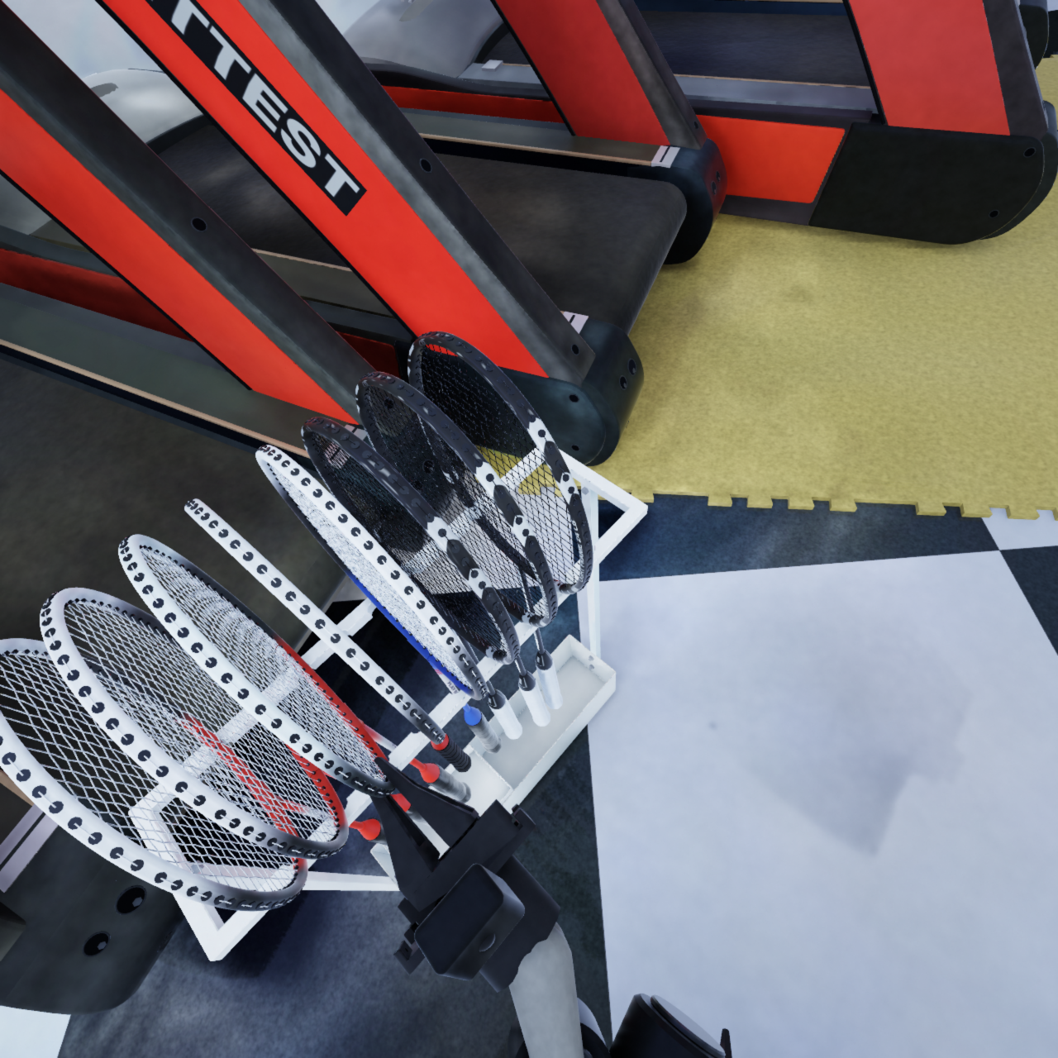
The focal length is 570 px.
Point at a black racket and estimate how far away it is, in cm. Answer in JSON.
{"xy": [482, 366], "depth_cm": 32.4}
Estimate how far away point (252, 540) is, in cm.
94.1
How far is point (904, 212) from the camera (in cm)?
148.7
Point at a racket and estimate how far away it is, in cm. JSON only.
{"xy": [59, 804], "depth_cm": 22.7}
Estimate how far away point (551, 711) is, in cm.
100.7
